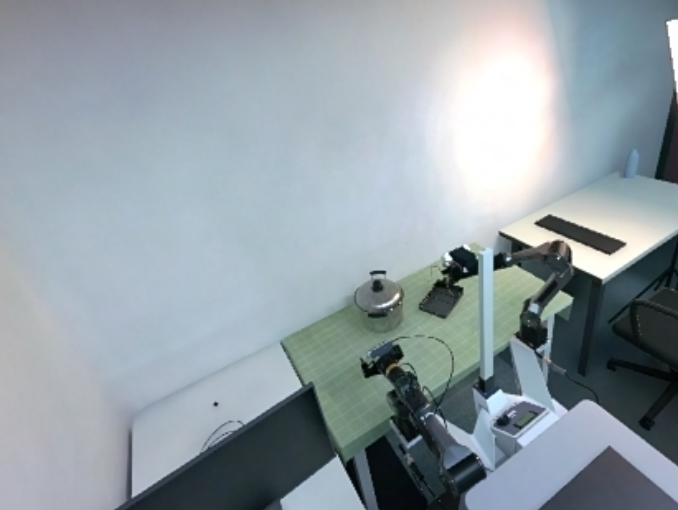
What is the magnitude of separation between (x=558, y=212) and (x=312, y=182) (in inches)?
64.13

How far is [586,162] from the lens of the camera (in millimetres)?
2274

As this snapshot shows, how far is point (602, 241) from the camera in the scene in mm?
1851

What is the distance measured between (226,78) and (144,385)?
1.194 meters

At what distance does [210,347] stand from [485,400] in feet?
3.500

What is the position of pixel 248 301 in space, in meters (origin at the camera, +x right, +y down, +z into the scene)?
(-0.369, 0.170, 1.574)

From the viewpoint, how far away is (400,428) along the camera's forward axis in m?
1.263

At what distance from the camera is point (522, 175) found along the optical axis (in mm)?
2036

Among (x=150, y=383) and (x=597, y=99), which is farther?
(x=597, y=99)

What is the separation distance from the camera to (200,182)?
4.165 ft

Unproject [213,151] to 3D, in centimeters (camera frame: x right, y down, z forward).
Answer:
(-42.8, -36.9, 124.0)

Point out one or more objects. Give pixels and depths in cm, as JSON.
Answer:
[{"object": "silver pot lid", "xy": [365, 299], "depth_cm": 160.9}, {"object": "dark grey rack", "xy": [434, 301], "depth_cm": 174.9}]

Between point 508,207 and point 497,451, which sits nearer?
point 497,451

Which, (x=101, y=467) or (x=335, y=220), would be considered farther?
(x=335, y=220)

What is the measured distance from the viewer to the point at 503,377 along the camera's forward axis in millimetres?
2230

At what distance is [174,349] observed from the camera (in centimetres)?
152.0

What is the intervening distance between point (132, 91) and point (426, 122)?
1.142 metres

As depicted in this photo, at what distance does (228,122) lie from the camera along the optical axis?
1.217 metres
